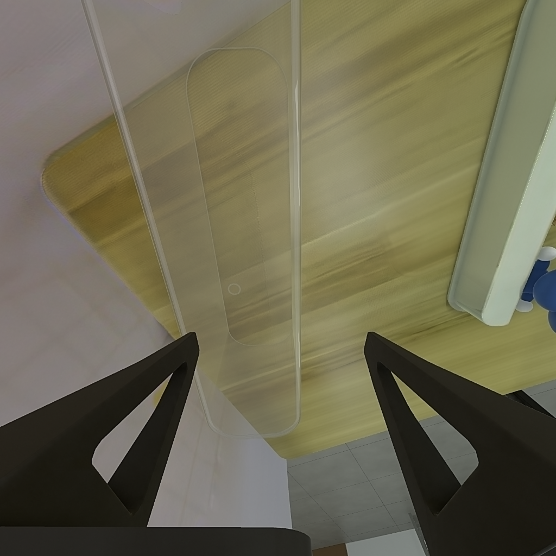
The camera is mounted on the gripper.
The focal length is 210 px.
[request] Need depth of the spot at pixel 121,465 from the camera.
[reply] approx. 7.6 centimetres
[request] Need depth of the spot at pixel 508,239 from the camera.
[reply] approx. 20.6 centimetres
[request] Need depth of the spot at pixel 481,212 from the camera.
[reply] approx. 22.8 centimetres
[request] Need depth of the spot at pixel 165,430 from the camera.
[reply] approx. 8.3 centimetres
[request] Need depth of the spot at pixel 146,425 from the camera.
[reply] approx. 8.4 centimetres
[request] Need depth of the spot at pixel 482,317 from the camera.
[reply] approx. 24.5 centimetres
